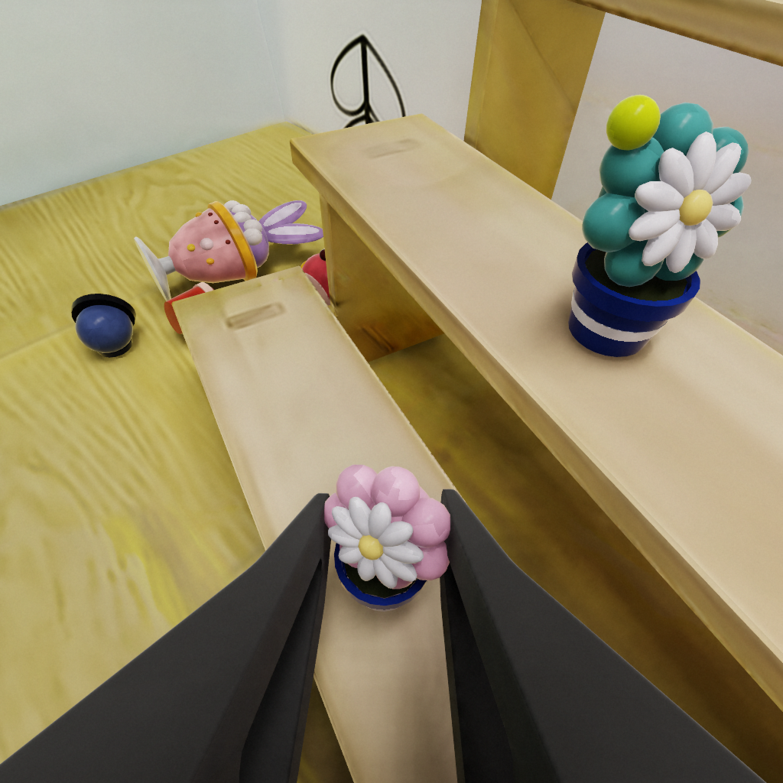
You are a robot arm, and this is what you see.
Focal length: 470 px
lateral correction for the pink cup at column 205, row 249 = left
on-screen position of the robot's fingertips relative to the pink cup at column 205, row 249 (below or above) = below
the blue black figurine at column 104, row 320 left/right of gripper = left
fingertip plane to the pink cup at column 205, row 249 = 18.5 centimeters
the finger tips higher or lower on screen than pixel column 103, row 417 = lower
